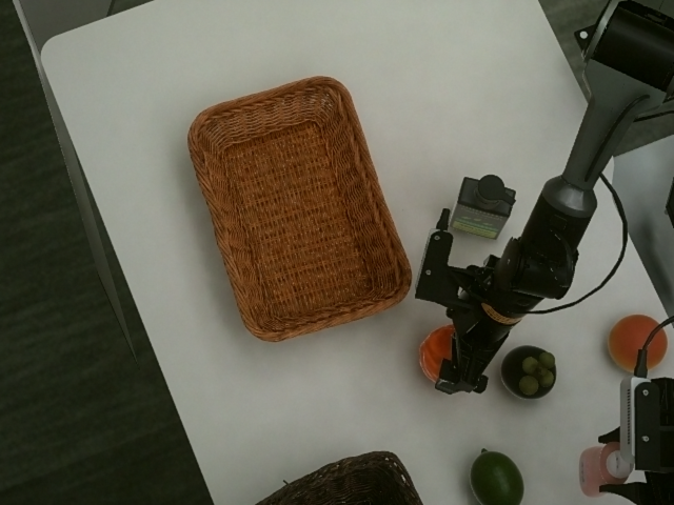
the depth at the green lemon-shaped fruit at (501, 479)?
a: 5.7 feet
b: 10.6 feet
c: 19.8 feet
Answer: a: 5.7 feet
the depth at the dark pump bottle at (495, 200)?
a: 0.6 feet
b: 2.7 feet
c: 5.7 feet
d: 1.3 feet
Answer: c: 5.7 feet
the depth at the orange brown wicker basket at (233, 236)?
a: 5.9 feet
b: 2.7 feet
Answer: a: 5.9 feet
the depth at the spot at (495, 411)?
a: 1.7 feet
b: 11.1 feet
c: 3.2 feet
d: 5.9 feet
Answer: d: 5.9 feet
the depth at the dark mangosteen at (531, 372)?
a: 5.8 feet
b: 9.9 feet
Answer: a: 5.8 feet
